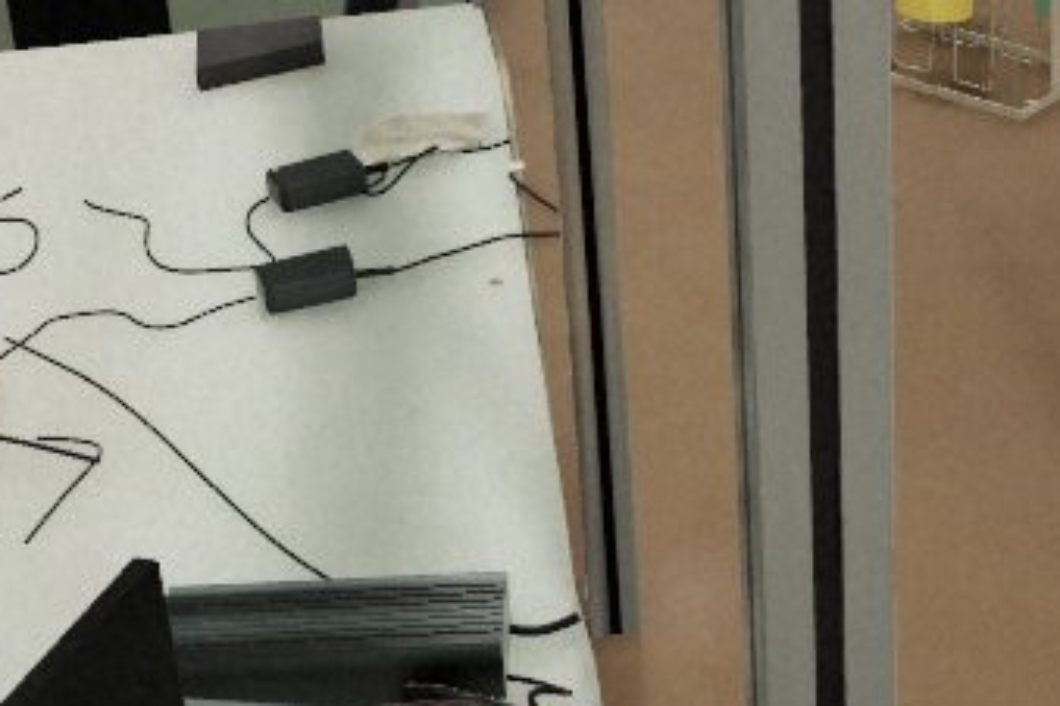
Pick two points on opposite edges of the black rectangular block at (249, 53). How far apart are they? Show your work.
Actual size ≈ 12.8 cm
Edges: (197, 60), (324, 45)
Size in pixels = √((324 − 197)² + (60 − 45)²) = 128 px
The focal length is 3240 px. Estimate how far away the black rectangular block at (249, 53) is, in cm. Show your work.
Distance from the camera = focal length × actual size ÷ size in pixels = 3240 × 12.8 ÷ 128 = 324.0 cm
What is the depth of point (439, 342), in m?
2.75
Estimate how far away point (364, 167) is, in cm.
298.2
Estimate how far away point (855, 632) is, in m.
0.96
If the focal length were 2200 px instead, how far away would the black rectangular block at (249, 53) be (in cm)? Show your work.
Distance from the camera = focal length × actual size ÷ size in pixels = 2200 × 12.8 ÷ 128 = 220.0 cm
